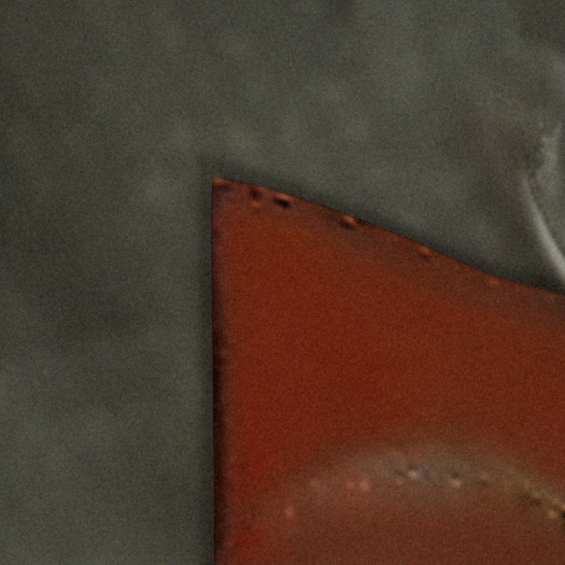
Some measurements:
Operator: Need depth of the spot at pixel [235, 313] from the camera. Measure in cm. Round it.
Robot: 18cm from the camera.
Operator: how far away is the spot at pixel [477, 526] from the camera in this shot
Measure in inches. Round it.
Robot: The camera is 7in from the spot at pixel [477, 526].
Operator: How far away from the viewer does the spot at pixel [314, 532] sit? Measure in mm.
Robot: Around 172mm.
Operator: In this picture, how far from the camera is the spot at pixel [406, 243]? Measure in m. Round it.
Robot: That's 0.18m.
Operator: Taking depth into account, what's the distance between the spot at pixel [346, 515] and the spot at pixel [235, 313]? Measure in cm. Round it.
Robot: Around 4cm.
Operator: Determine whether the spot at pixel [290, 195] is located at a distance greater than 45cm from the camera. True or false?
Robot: False
